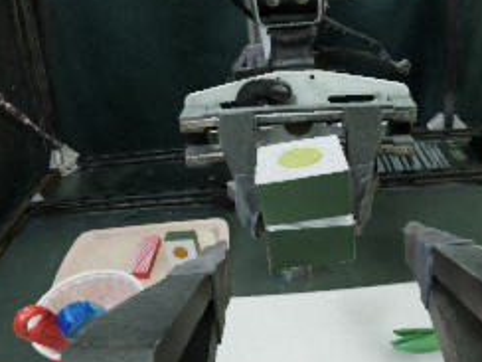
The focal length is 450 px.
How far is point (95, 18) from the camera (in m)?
0.68
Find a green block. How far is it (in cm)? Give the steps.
Location: (328, 242)
Endpoints: (269, 249), (355, 237)
Size in the image = √((355 − 269)² + (249 − 237)²) = 87 px
True size ≈ 3.7 cm
Distance from the camera = focal length × true size ÷ size in the image = 450 × 3.7 ÷ 87 = 19.1 cm
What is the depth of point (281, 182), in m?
0.18
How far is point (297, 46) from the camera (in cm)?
29.3
